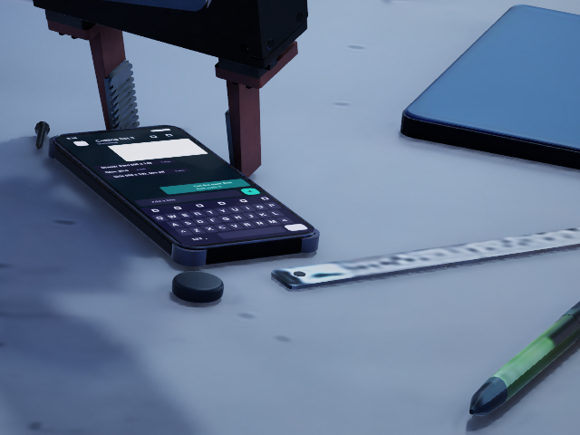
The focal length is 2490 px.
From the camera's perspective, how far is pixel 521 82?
1.440 m

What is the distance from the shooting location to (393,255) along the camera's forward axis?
3.935 ft

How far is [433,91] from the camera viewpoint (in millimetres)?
1407

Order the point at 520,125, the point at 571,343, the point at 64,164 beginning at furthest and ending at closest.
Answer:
the point at 520,125, the point at 64,164, the point at 571,343

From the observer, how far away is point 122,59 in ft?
4.263

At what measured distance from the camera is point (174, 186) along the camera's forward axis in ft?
4.056

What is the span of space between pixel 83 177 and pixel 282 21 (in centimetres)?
13.1

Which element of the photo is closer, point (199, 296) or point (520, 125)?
point (199, 296)

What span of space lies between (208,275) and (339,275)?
0.067 m

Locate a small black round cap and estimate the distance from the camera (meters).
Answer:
(183, 284), 1.129 meters

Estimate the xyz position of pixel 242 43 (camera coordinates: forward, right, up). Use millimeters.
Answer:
(1205, -23, 84)

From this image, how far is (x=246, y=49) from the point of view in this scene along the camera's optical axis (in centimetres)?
120.6

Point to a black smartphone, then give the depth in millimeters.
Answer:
(233, 210), 1213 millimeters

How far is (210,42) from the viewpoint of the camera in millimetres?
1216

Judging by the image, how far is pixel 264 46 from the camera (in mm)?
1202

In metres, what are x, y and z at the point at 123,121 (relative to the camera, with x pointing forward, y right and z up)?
(1.310, -0.087, 0.050)

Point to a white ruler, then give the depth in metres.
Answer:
[369,263], 1.187 metres

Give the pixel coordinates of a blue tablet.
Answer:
(566, 60)

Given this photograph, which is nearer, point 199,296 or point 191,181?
point 199,296

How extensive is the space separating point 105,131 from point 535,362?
0.321 meters

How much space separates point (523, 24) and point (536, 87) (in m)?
0.126
